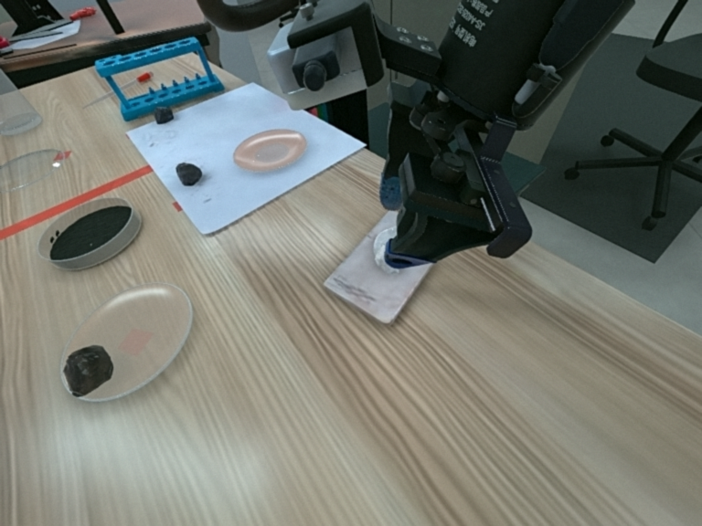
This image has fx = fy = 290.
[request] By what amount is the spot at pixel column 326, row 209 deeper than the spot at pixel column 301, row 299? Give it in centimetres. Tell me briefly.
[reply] Around 6.2 cm deeper.
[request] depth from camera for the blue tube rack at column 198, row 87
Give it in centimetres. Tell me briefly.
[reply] Depth: 49.0 cm.
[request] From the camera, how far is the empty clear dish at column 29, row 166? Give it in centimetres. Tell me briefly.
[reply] It's about 39.2 cm away.
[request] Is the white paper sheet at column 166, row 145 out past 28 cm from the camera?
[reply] yes
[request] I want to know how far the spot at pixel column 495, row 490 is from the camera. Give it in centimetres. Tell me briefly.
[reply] The camera is 15.1 cm from the spot at pixel column 495, row 490.
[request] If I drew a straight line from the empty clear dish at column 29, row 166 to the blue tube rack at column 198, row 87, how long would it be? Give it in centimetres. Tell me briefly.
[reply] Approximately 25.9 cm.
